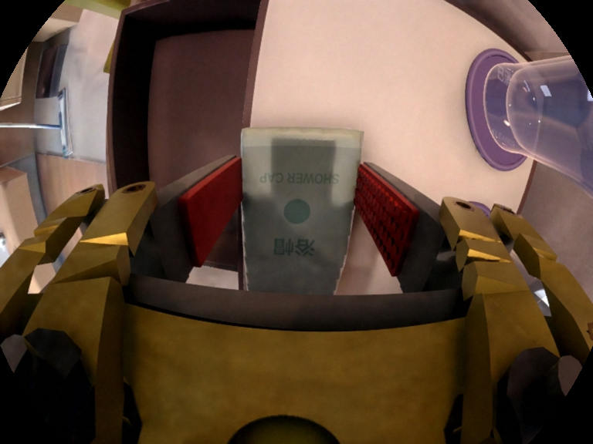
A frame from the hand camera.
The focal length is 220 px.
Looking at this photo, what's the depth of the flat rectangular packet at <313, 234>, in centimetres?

11.6 centimeters

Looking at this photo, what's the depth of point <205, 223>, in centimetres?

6.2 centimeters

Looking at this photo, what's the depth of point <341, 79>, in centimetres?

9.4 centimeters

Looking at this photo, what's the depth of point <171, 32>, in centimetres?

13.2 centimeters

